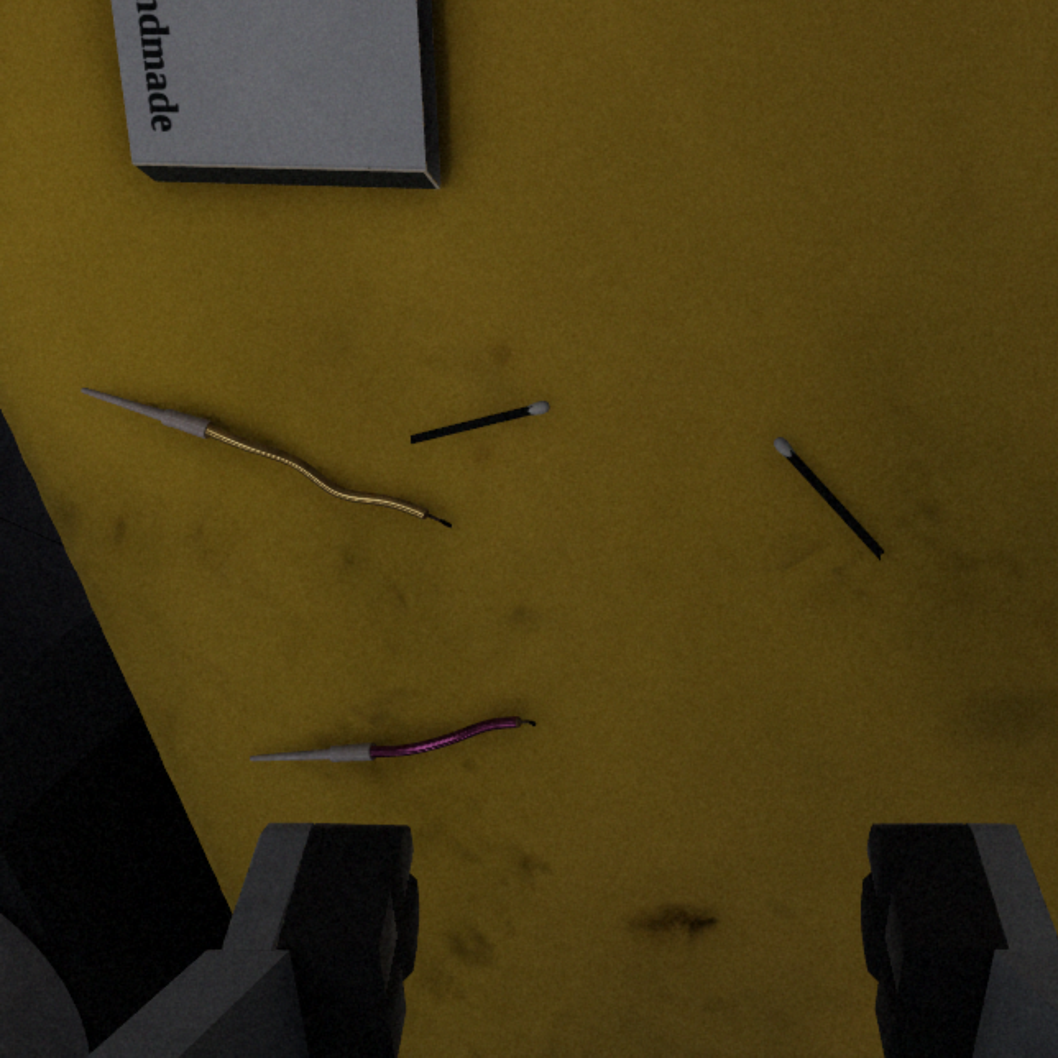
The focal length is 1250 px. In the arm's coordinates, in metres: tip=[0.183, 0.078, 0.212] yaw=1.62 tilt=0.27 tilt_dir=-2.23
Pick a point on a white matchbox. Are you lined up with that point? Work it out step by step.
White matchbox: at (248, 2)
Spot straight below the gripper: (802, 351)
Error right in the picture ≈ -0.144 m
Error up in the picture ≈ 0.087 m
Picture right, in the arm's axes = (cos(yaw), sin(yaw)) = (cos(1.62), sin(1.62)) = (-0.049, 0.999)
Picture up, in the arm's axes = (-sin(yaw), cos(yaw)) = (-0.999, -0.049)
Move = error right × picture right + error up × picture up = -0.144 × (-0.049, 0.999) + 0.087 × (-0.999, -0.049) = (-0.080, -0.148) m
New position = tip + move = (0.183, 0.078) + (-0.080, -0.148) = (0.103, -0.070) m
Distance to move = √((-0.080)² + (-0.148)²) = 0.168 m
Lined up (within 0.02 m)? 0.168 ≥ 0.02, so no
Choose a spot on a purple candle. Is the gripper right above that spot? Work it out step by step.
Purple candle: at (508, 722)
Spot straight below the gripper: (802, 351)
Error right in the picture ≈ -0.083 m
Error up in the picture ≈ -0.121 m
Picture right, in the arm's axes = (cos(yaw), sin(yaw)) = (cos(1.62), sin(1.62)) = (-0.049, 0.999)
Picture up, in the arm's axes = (-sin(yaw), cos(yaw)) = (-0.999, -0.049)
Move = error right × picture right + error up × picture up = -0.083 × (-0.049, 0.999) + (-0.121) × (-0.999, -0.049) = (0.125, -0.077) m
New position = tip + move = (0.183, 0.078) + (0.125, -0.077) = (0.308, 0.001) m
Distance to move = √(0.125² + (-0.077)²) = 0.147 m
Lined up (within 0.02 m)? 0.147 ≥ 0.02, so no
